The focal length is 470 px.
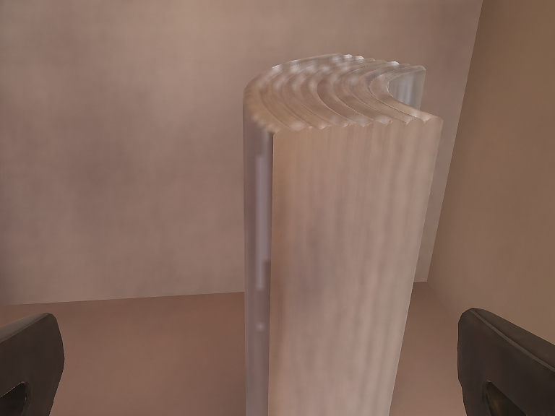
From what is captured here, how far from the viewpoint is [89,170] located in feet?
1.14

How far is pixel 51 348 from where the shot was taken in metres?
0.10

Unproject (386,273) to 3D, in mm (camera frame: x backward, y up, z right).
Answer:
(-159, -22, 37)

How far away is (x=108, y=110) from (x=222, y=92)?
80mm

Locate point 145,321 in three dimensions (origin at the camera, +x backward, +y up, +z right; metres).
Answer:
(-0.376, -0.091, -0.106)

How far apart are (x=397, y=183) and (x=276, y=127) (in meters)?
0.04

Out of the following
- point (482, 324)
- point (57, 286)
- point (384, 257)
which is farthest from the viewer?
point (57, 286)

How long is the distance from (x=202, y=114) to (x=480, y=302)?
0.24 meters

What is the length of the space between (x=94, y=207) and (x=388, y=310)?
0.27 meters

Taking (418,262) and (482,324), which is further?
(418,262)

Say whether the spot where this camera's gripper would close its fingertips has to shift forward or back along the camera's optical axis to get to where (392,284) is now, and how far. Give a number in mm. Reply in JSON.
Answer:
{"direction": "forward", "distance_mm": 61}

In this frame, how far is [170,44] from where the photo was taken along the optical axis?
315 millimetres

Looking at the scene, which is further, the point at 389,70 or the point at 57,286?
the point at 57,286

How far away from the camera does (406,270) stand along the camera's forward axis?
0.16m

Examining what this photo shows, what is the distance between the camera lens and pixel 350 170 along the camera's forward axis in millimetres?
136

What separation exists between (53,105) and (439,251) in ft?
1.07

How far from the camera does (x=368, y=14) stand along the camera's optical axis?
322 millimetres

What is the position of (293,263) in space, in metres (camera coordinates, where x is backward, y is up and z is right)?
(-0.144, -0.017, 0.005)

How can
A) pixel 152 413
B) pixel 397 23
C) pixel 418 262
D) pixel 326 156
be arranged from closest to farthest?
pixel 326 156 → pixel 152 413 → pixel 397 23 → pixel 418 262

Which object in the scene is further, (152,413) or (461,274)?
(461,274)

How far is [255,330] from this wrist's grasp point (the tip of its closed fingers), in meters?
0.07

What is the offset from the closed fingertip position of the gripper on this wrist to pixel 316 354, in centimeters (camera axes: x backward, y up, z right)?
(-6.4, -2.5, 1.8)

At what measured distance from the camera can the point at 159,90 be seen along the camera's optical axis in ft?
1.07

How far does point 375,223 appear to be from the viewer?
147 mm

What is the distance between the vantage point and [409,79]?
20.8 cm

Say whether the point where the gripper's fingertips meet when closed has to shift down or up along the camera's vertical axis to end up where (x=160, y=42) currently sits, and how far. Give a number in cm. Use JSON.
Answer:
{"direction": "up", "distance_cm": 13.8}

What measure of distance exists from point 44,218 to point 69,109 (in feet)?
0.30
